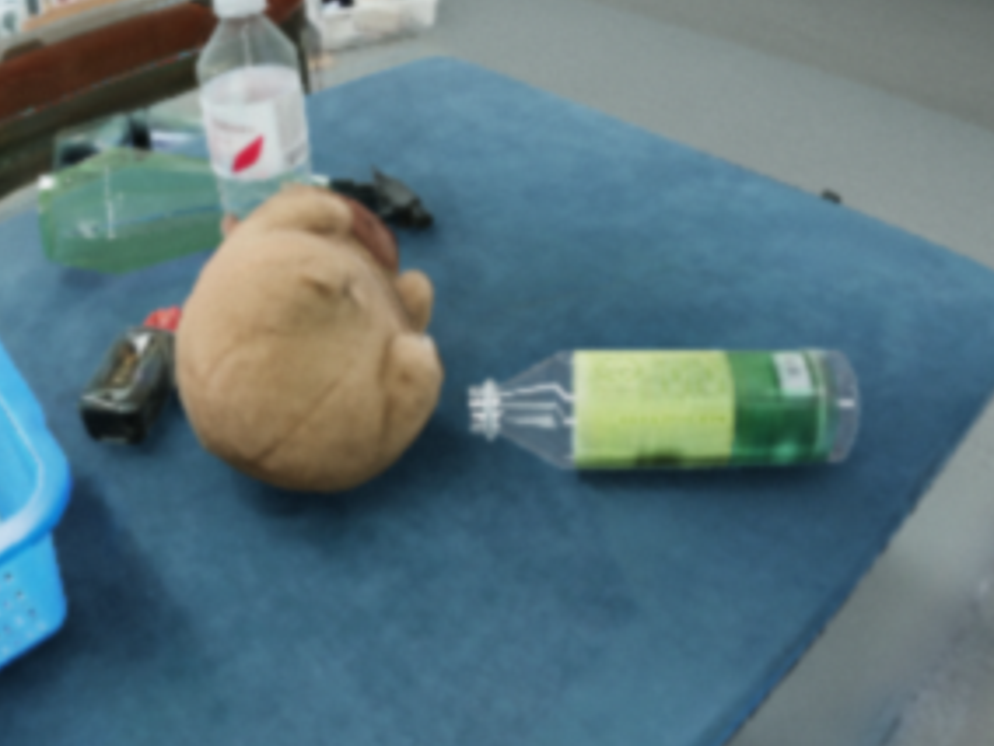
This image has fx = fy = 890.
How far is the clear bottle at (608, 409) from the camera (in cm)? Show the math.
True size ≈ 20.9 cm
Edge pixels: (469, 409), (860, 409)
Size in pixels = 860 - 469 = 391 px
Depth = focal length · true size / size in pixels = 890 · 20.9 / 391 = 47.6 cm
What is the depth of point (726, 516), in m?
0.462
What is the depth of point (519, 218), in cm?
70.0
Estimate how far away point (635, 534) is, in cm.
44.9
